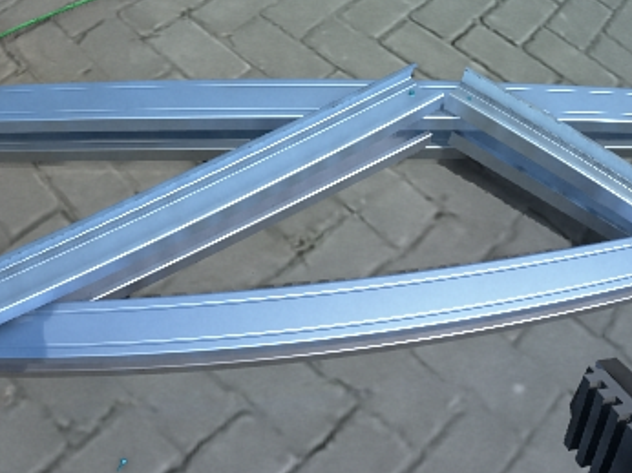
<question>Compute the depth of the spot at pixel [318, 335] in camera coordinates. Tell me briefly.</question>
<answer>Roughly 704 mm from the viewpoint.</answer>
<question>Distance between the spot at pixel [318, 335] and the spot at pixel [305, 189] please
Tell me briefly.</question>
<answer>Around 255 mm, point to point.</answer>
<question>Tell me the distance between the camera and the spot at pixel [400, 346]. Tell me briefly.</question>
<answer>About 794 mm from the camera.</answer>
